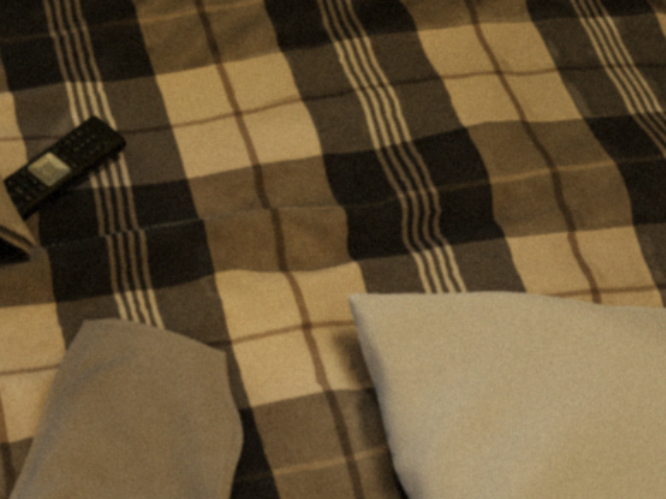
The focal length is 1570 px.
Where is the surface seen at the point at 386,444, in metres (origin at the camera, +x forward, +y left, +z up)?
(1.457, -0.049, -0.179)

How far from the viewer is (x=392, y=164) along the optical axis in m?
1.699

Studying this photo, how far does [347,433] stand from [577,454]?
208mm

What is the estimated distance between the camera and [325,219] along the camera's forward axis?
162.7cm

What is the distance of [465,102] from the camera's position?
5.792ft

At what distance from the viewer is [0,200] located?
4.901ft

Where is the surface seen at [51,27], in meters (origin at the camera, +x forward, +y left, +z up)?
(1.740, 0.313, 0.248)

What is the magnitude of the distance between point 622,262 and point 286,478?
1.519 ft

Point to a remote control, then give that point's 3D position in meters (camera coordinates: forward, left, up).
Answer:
[54, 180], at (1.572, 0.281, 0.071)

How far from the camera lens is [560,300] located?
5.017ft

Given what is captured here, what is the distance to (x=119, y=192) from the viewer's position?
1.618 m

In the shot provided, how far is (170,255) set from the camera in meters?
1.567

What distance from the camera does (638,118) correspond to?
5.937 ft
